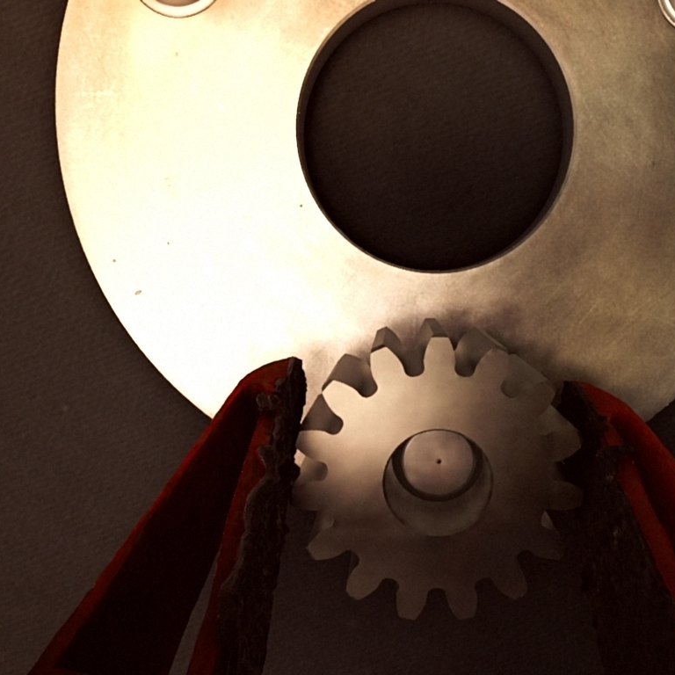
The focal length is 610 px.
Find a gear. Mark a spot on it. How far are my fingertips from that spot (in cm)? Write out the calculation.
Where the fingertips would meet: pixel (433, 403), depth ≈ 10.6 cm
Gear: pixel (516, 427), depth ≈ 8.5 cm
Forward = object depth − fingertip depth = 8.5 − 10.6 = -2.1 cm
Right of the fingertips ≈ 1.1 cm
Down from the fingertips ≈ 0.1 cm
Distance = √(forward² + right² + down²) = √((-2.1)² + 1.1² + 0.1²) = 2.4 cm
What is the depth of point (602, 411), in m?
0.095
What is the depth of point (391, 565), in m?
0.087
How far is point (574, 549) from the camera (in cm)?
13.1
